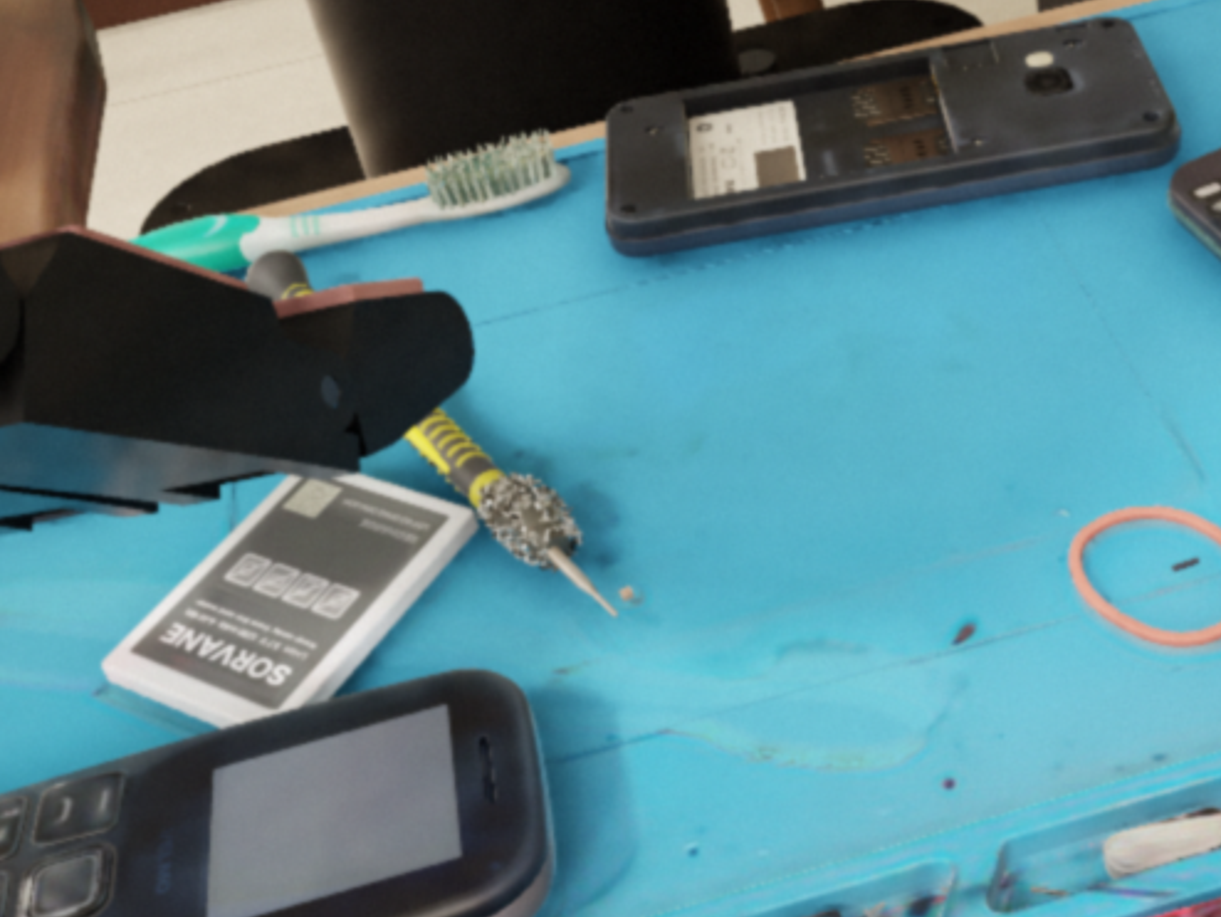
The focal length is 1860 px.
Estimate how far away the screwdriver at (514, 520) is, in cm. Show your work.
Real size ~ 1.3 cm
Endpoints: (498, 541), (544, 484)
Size in pixels = sqrt((544 - 498)**2 + (541 - 484)**2) = 73 px
Distance from the camera = focal length * real size / size in pixels = 1860 * 1.3 / 73 = 33.1 cm
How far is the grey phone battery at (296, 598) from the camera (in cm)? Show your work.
Real size ~ 5.5 cm
Endpoints: (184, 711), (406, 489)
Size in pixels = sqrt((406 - 184)**2 + (711 - 489)**2) = 314 px
Distance from the camera = focal length * real size / size in pixels = 1860 * 5.5 / 314 = 32.6 cm
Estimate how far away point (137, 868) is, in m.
0.267
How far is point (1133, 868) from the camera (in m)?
0.255
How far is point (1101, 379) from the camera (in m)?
0.344
